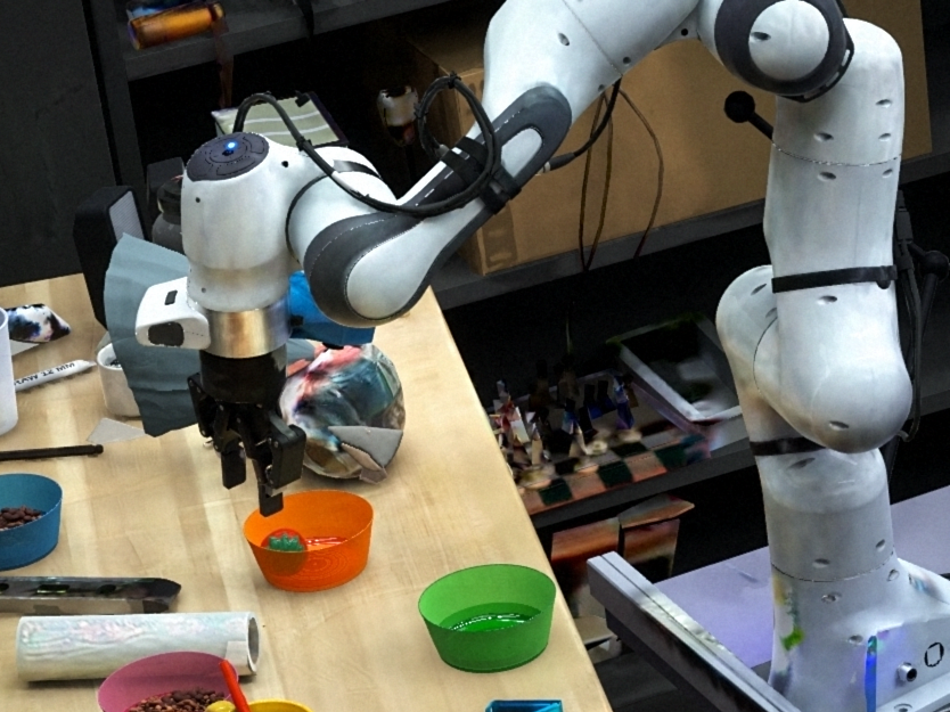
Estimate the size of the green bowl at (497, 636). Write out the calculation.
Physical span ≈ 11.6 cm
Opposite edges: (422, 618), (552, 618)
Span in pixels = 552 − 422 = 130 px
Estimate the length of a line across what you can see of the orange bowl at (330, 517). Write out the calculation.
Physical span ≈ 11.6 cm
Opposite edges: (247, 541), (370, 541)
Span in pixels = 370 − 247 = 123 px
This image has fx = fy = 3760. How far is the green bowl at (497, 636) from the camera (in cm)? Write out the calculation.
Distance = focal length × physical span ÷ span in pixels = 3760 × 11.6 ÷ 130 = 335.5 cm
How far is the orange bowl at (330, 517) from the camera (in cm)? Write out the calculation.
Distance = focal length × physical span ÷ span in pixels = 3760 × 11.6 ÷ 123 = 354.6 cm
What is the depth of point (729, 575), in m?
3.689
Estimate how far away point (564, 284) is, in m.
5.116
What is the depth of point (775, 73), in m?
3.053
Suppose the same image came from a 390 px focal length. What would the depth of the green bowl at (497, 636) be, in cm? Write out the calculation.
Distance = focal length × physical span ÷ span in pixels = 390 × 11.6 ÷ 130 = 34.8 cm
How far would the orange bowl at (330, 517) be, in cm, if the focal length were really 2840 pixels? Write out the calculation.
Distance = focal length × physical span ÷ span in pixels = 2840 × 11.6 ÷ 123 = 267.8 cm
